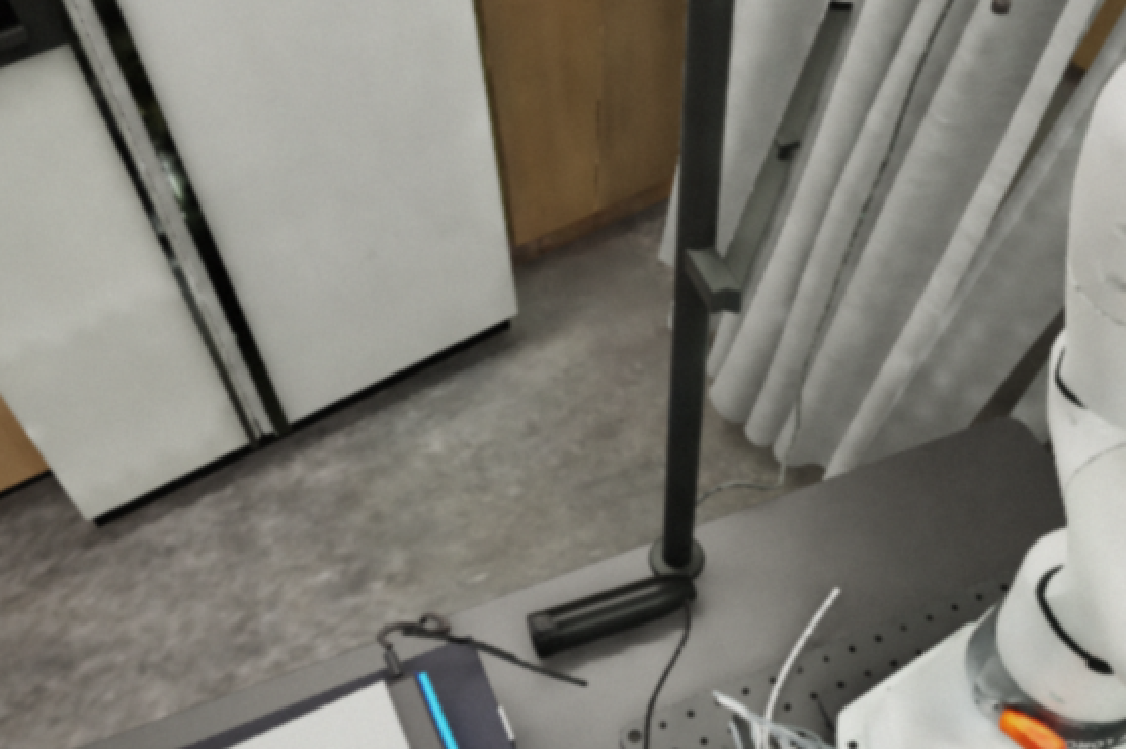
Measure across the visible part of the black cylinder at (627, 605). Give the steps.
True size ≈ 15.2 cm
Edges: (530, 638), (694, 584)
Apparent size = √((694 - 530)² + (638 - 584)²) = 173 px
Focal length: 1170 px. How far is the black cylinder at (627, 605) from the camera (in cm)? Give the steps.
Distance from the camera = focal length × true size / apparent size = 1170 × 15.2 / 173 = 102.8 cm
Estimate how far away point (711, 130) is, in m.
0.703
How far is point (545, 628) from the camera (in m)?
0.990
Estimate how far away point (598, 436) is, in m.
2.174
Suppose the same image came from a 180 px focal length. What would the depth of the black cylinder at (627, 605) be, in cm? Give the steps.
Distance from the camera = focal length × true size / apparent size = 180 × 15.2 / 173 = 15.8 cm
